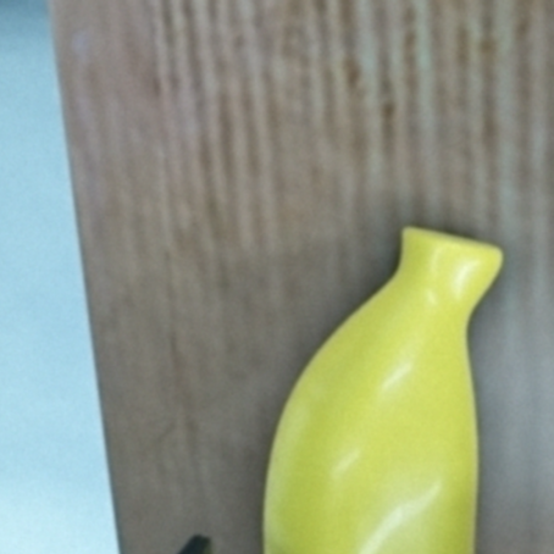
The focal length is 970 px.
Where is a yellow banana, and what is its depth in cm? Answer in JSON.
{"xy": [369, 514], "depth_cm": 13.9}
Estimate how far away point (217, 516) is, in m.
0.176
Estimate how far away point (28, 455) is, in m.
0.984
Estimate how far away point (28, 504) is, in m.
1.001
